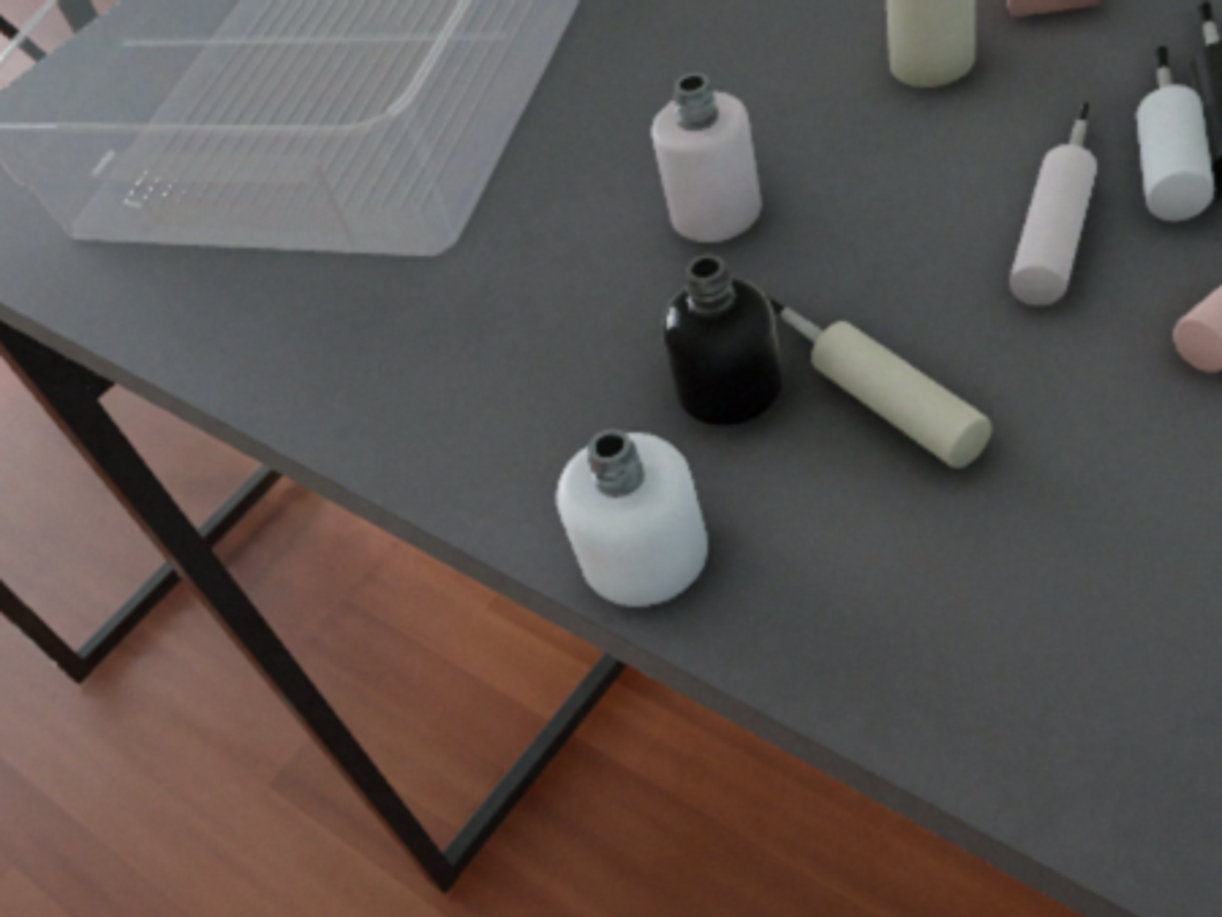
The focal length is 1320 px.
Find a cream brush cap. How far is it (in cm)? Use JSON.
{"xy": [926, 401], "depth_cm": 35.4}
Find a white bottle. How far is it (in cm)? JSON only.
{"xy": [635, 491], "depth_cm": 33.2}
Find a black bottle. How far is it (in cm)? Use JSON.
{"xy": [719, 360], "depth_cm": 36.2}
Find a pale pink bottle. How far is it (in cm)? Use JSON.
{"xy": [714, 197], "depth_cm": 41.8}
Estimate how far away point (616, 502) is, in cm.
33.2
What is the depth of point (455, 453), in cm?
40.1
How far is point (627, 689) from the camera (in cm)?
120.7
